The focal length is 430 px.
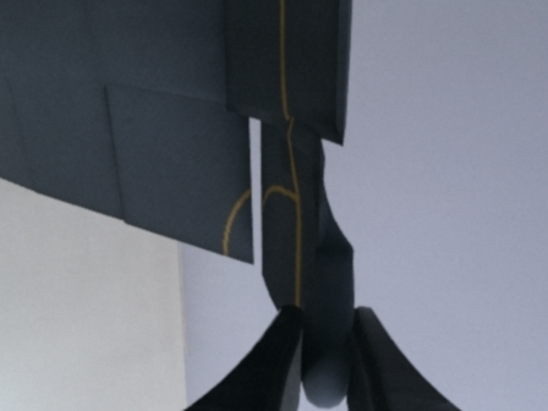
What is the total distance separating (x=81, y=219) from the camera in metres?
0.499

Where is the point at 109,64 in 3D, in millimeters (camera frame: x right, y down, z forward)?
(-75, -68, 213)

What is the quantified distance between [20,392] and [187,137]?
16.75 inches

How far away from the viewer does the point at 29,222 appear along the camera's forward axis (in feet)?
1.506

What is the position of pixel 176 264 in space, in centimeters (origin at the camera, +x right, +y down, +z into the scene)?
(-12.5, 8.0, 62.4)

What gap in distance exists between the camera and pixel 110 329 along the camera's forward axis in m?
0.563

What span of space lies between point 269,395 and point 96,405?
0.575 m

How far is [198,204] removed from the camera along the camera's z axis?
21.1cm

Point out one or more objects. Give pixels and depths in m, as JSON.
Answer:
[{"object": "denim trousers", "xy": [185, 25], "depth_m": 0.177}]

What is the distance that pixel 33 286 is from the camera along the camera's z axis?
18.79 inches

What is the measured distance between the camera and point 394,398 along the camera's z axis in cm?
7.5

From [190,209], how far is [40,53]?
118mm

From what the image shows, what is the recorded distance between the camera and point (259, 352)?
93 millimetres

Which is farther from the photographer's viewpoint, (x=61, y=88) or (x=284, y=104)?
(x=61, y=88)

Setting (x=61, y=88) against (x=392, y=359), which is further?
(x=61, y=88)

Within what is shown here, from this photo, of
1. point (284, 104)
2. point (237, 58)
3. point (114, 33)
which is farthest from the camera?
point (114, 33)

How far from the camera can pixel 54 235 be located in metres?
0.481

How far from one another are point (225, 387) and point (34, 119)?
0.783ft
